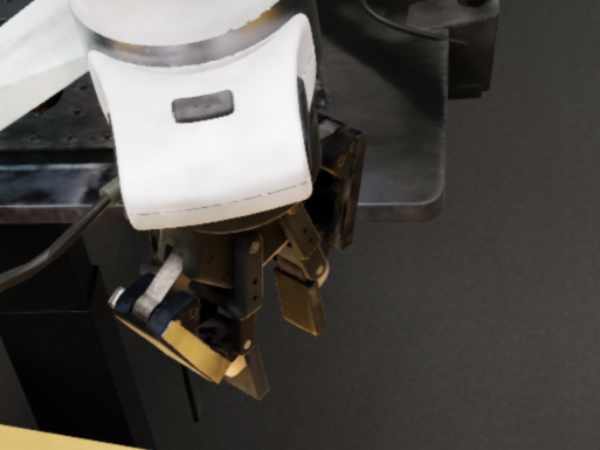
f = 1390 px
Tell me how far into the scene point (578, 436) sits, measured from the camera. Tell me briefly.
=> 171 centimeters, roughly.
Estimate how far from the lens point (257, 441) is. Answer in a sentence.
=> It's roughly 175 centimeters from the lens.
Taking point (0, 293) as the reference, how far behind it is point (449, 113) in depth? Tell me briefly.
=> By about 105 centimeters.
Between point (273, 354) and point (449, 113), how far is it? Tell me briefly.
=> 52 centimeters
